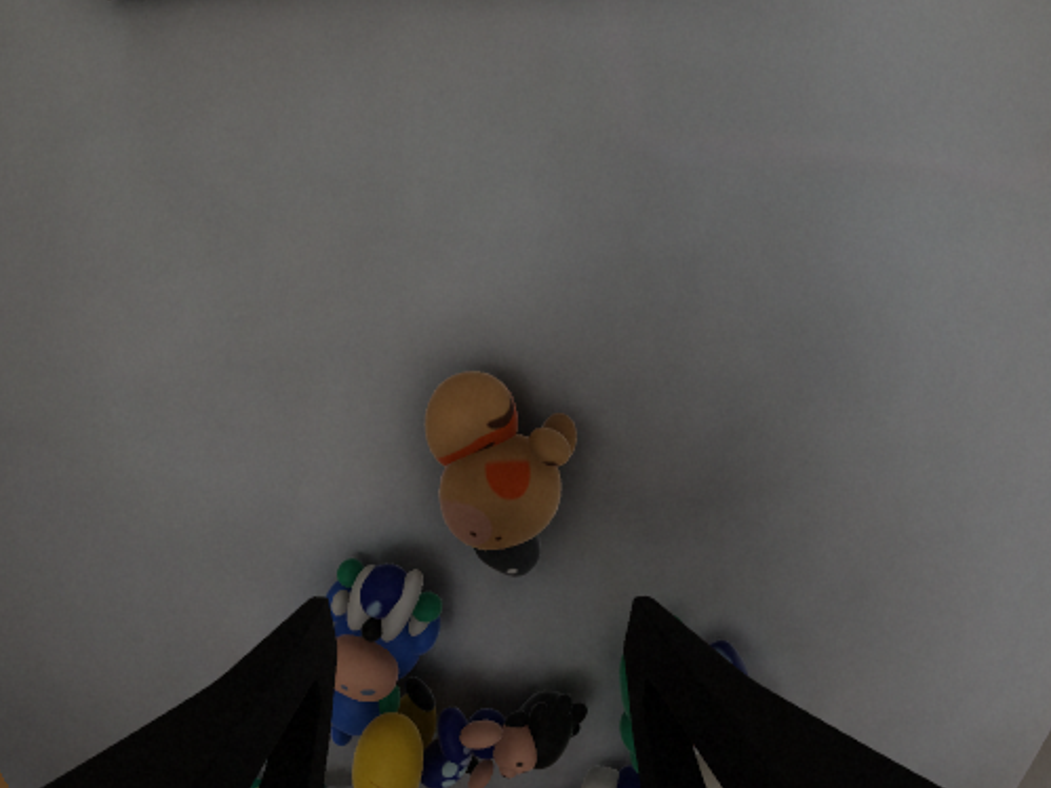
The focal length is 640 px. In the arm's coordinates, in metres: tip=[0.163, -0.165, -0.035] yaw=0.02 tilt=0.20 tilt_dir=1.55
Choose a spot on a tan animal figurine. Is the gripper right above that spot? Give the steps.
Tan animal figurine: pixel (517, 470)
Going straight down, the gripper lands at: (477, 510)
Error right in the image ≈ 0.010 m
Error up in the image ≈ 0.010 m
Image right, in the arm's axes = (cos(yaw), sin(yaw)) = (cos(0.02), sin(0.02)) = (1.000, 0.020)
Image up, in the arm's axes = (-sin(yaw), cos(yaw)) = (-0.020, 1.000)
Move = error right × image right + error up × image up = 0.010 × (1.000, 0.020) + 0.010 × (-0.020, 1.000) = (0.010, 0.010) m
Target = tip + move = (0.163, -0.165) + (0.010, 0.010) = (0.173, -0.155) m
Length of the move = √(0.010² + 0.010²) = 0.014 m
Lined up (within 0.02 m)? 0.014 < 0.02, so yes
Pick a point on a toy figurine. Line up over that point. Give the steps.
Toy figurine: pixel (519, 738)
Going straight down, the gripper lands at: (477, 510)
Error right in the image ≈ 0.014 m
Error up in the image ≈ -0.084 m
Image right, in the arm's axes = (cos(yaw), sin(yaw)) = (cos(0.02), sin(0.02)) = (1.000, 0.020)
Image up, in the arm's axes = (-sin(yaw), cos(yaw)) = (-0.020, 1.000)
Move = error right × image right + error up × image up = 0.014 × (1.000, 0.020) + (-0.084) × (-0.020, 1.000) = (0.016, -0.084) m
Target = tip + move = (0.163, -0.165) + (0.016, -0.084) = (0.179, -0.249) m
Length of the move = √(0.016² + (-0.084)²) = 0.086 m
Lined up already (within 0.02 m)? 0.086 ≥ 0.02, so no
